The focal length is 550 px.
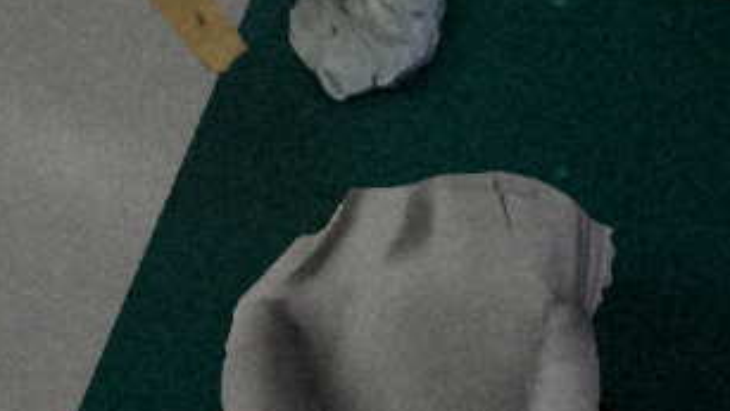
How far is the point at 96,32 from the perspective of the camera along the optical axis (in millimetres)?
215

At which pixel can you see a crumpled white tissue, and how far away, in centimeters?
(395, 10), 18.4 centimeters

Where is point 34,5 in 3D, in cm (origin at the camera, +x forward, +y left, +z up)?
(21.7, 11.8, 7.3)

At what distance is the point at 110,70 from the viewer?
0.213 meters

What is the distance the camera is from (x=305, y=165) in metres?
0.206

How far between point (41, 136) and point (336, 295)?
168 millimetres

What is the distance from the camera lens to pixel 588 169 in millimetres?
198

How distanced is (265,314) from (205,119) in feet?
0.456

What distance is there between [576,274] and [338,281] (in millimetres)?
40

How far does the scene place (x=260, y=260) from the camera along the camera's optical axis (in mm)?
205

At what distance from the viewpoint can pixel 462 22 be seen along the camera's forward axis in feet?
0.674

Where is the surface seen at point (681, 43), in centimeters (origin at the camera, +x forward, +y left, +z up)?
(19.9, -12.2, 6.2)

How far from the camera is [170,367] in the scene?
0.204 meters

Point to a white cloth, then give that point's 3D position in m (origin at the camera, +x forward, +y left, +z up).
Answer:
(331, 376), at (0.088, 0.004, -0.027)

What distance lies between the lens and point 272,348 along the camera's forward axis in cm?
8.2

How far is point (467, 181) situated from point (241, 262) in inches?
4.91
